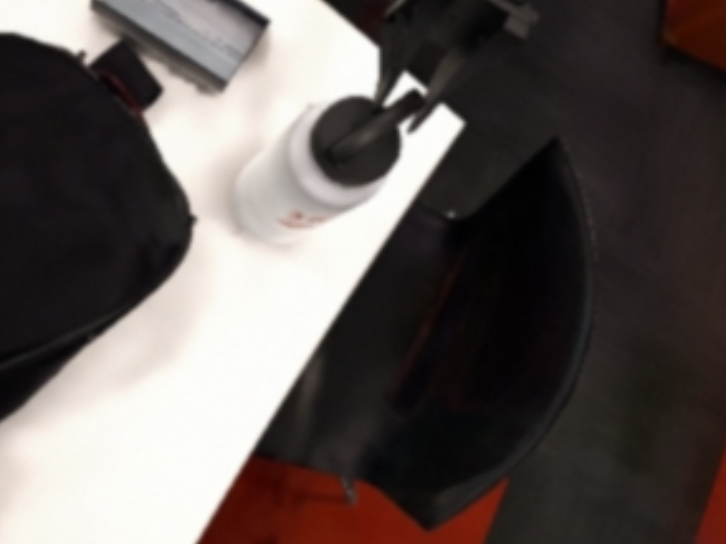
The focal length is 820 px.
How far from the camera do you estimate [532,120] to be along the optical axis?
6.084 feet

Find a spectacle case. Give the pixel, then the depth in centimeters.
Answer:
[203, 44], 82.4 centimeters

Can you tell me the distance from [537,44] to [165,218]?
4.725ft

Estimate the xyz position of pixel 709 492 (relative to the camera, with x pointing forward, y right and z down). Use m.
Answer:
(1.928, 0.890, 0.570)

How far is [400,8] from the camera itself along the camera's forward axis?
0.593 m

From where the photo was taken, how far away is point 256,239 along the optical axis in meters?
0.833

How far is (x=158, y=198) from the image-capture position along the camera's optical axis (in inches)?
26.27

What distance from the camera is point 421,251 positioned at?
1.193 metres

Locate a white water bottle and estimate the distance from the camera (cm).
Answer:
(294, 196), 67.2 cm

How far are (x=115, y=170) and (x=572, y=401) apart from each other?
1387 millimetres

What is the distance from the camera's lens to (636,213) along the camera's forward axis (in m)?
1.938

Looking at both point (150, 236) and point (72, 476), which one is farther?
point (72, 476)

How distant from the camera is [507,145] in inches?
71.63

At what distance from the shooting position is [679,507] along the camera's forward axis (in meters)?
1.884

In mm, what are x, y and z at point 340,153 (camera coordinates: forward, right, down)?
(575, -17, -84)

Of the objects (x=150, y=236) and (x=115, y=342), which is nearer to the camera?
(x=150, y=236)

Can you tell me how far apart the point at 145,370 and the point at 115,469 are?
0.099m

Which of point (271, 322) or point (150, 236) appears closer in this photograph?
point (150, 236)

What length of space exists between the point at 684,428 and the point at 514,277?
1.159 metres
